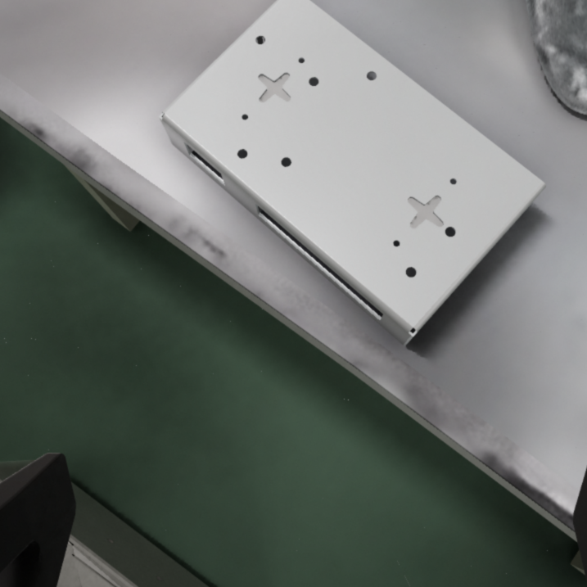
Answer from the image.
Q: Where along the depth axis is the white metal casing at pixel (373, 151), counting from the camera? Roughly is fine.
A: 0.26 metres, roughly.
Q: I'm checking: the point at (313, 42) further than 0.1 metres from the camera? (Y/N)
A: Y.
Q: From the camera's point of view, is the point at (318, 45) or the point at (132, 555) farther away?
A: The farther one is the point at (132, 555).
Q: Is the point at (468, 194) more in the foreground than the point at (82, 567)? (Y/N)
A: Y.
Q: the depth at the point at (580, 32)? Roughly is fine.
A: Its depth is about 0.26 metres.
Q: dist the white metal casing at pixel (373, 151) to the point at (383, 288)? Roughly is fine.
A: The distance is about 0.06 metres.
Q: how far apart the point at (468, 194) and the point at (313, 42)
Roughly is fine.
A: ~0.09 metres
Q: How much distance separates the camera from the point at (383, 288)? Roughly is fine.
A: Approximately 0.25 metres.
